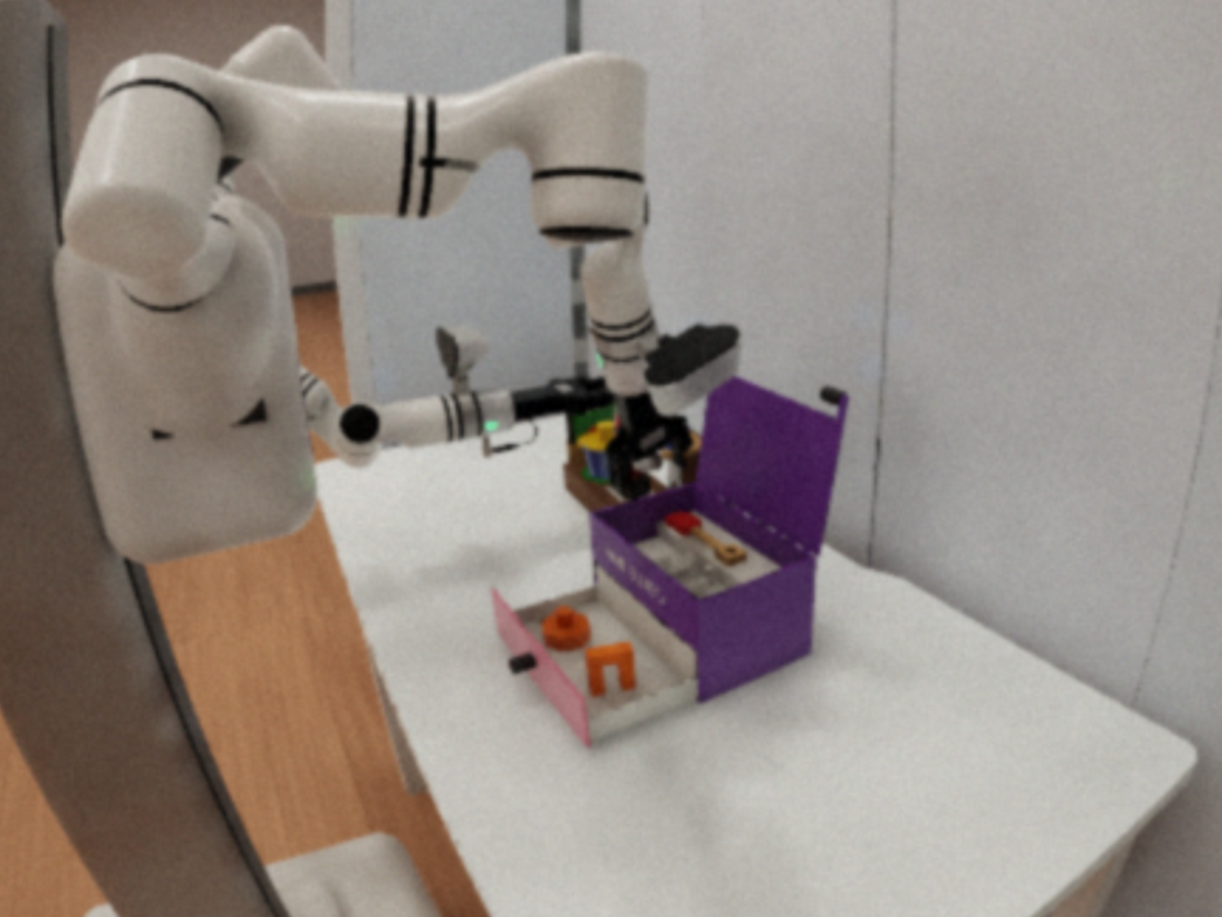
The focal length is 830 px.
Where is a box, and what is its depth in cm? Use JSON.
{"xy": [745, 624], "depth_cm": 76.1}
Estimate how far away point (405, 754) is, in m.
1.43
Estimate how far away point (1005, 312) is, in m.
0.81
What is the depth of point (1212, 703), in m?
0.64
